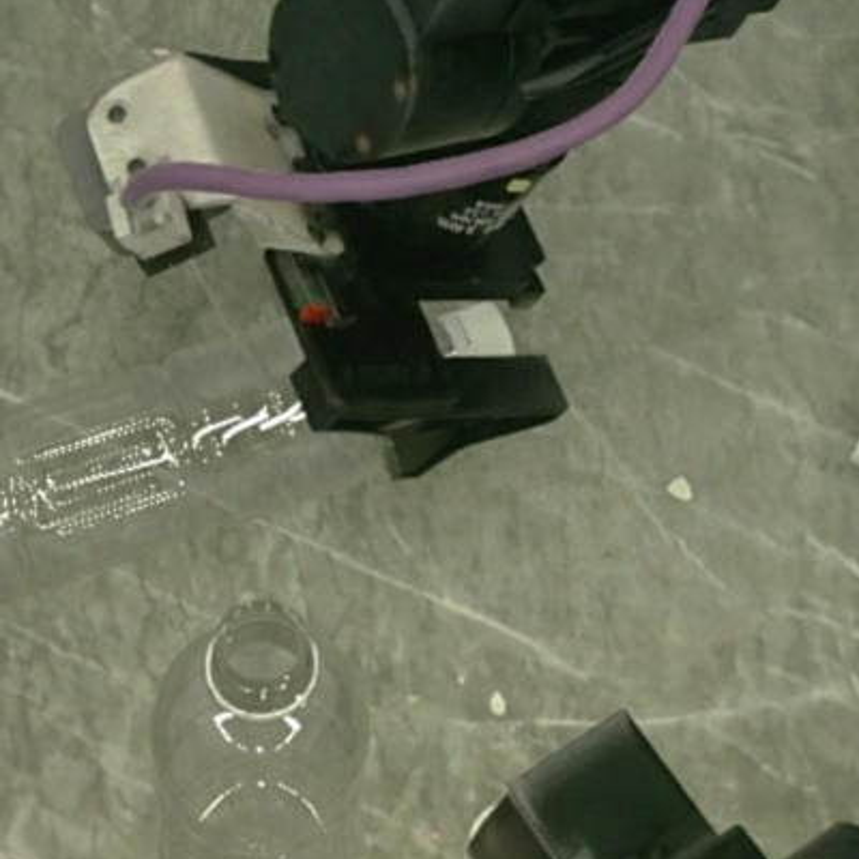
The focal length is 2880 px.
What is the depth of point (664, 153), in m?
1.121
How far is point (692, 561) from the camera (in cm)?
103.5
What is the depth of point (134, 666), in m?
0.986
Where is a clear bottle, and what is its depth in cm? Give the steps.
Pixel: (265, 772)
Edges: (150, 743), (368, 743)
Span in pixels = 368 - 150 = 218 px
Real span ≈ 6.2 cm
Depth = focal length × real span / span in pixels = 2880 × 6.2 / 218 = 81.9 cm
